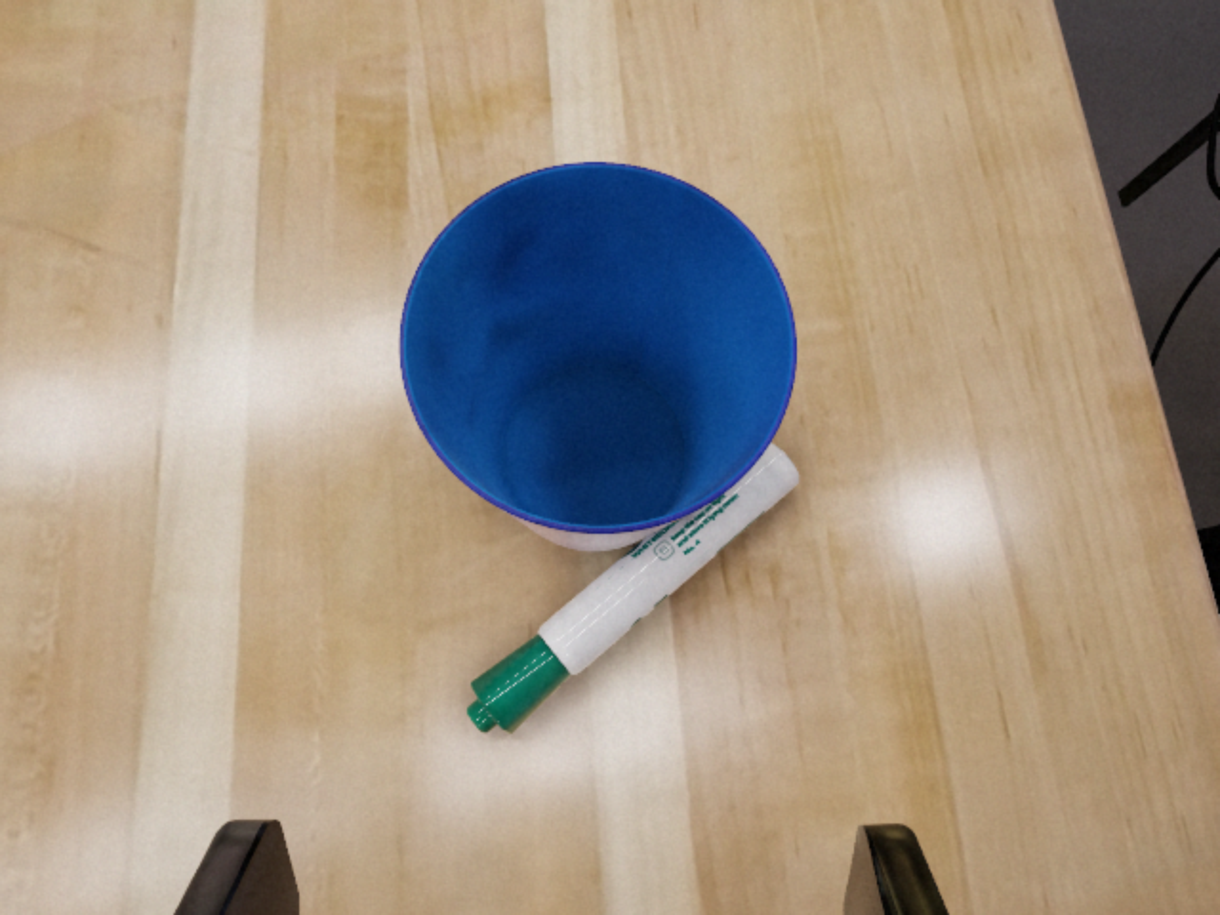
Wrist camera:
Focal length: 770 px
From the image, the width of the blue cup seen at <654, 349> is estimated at 83 mm.
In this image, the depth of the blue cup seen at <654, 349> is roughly 232 mm.
